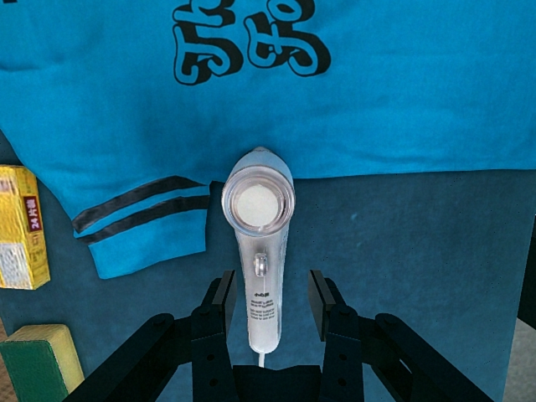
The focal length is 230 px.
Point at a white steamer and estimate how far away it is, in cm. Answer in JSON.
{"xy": [257, 270], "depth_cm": 18.8}
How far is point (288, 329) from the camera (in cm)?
31.1
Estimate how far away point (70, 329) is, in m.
0.311
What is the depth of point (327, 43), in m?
0.236
